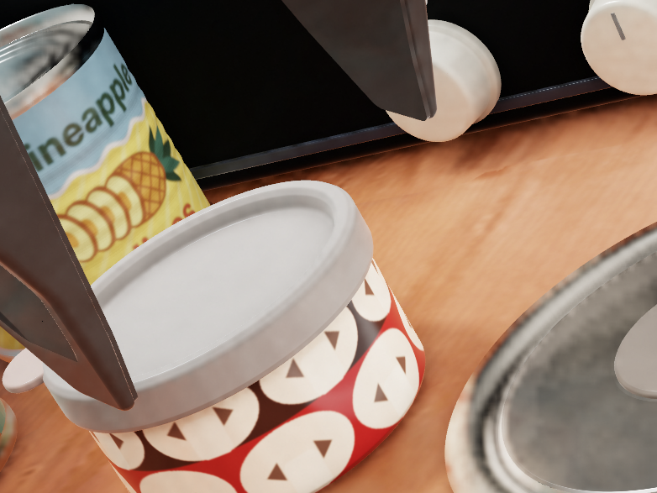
the point at (528, 485) or the point at (587, 16) nearer camera:
the point at (528, 485)
shallower of the point at (400, 175) and the point at (629, 226):
the point at (629, 226)
deeper of the point at (271, 354) and the point at (199, 172):
the point at (199, 172)
the point at (240, 183) camera range:
564 millimeters
